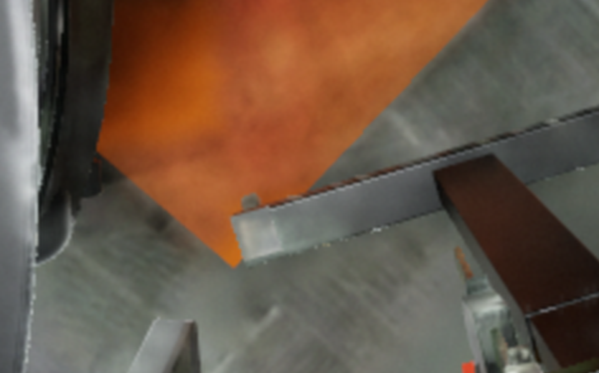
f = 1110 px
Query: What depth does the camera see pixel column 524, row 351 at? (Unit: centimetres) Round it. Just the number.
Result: 51
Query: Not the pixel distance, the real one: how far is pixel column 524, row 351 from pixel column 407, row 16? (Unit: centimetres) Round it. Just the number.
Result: 97
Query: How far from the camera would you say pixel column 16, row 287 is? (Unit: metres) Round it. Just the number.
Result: 0.37
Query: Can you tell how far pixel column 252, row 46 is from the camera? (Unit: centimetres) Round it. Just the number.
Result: 143
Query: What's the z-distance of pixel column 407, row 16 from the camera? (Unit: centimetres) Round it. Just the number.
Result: 143
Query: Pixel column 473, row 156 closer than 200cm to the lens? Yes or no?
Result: Yes.
